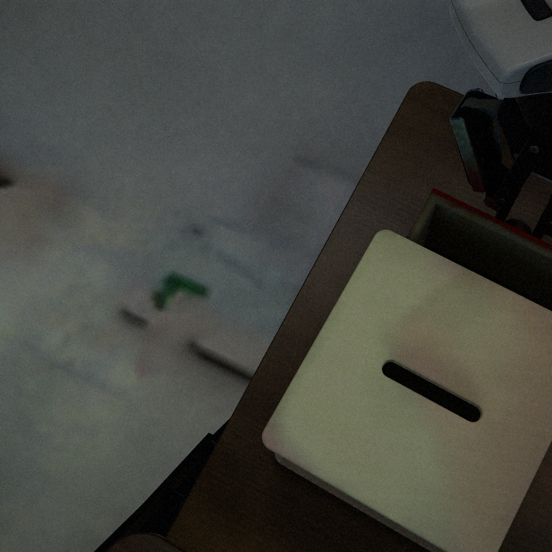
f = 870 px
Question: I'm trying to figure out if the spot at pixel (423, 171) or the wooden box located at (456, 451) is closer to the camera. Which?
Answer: the wooden box located at (456, 451)

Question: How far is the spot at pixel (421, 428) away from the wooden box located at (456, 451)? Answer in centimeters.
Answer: about 2.4 cm

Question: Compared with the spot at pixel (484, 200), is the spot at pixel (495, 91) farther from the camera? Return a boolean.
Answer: false

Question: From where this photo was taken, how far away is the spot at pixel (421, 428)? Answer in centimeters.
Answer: about 50.8 cm

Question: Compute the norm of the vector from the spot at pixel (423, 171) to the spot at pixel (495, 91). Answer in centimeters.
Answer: about 25.5 cm

